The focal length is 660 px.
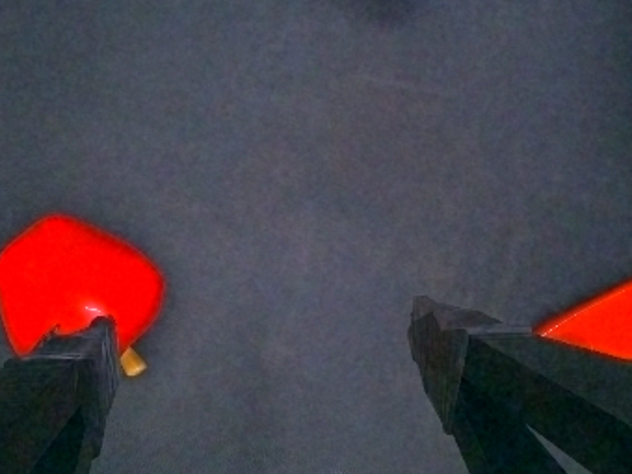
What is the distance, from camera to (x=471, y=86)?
0.769 ft

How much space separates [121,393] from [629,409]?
0.583 feet

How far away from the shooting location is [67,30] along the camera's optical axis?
213 mm

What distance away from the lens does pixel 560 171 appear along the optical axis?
0.24 metres

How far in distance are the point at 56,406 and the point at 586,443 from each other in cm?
7.9

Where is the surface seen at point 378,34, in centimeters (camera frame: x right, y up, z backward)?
(2.0, 6.7, -22.8)

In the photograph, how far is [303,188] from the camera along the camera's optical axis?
228 millimetres

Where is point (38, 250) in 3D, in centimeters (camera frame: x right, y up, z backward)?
(-8.8, -0.4, -20.0)

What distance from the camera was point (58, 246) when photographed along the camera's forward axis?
0.20 meters

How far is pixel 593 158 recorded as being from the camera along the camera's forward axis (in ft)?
0.80

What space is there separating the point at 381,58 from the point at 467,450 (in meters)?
0.14

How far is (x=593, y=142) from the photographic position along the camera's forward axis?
242 millimetres

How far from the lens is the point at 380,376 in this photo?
236mm

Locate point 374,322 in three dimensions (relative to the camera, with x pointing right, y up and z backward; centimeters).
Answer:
(2.0, -3.1, -23.5)

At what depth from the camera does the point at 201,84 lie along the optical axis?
8.68 inches

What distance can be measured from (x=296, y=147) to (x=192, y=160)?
36 millimetres

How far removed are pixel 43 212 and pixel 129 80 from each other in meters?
0.05

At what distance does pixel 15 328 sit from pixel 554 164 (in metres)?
0.19
